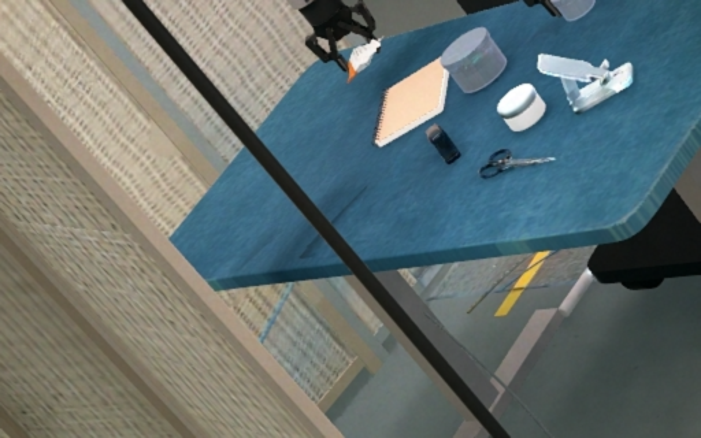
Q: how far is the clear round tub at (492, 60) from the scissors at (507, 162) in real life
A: Around 0.35 m
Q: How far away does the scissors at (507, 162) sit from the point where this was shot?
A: Around 3.11 m
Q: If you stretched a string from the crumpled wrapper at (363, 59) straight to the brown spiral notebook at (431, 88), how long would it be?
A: Around 0.20 m
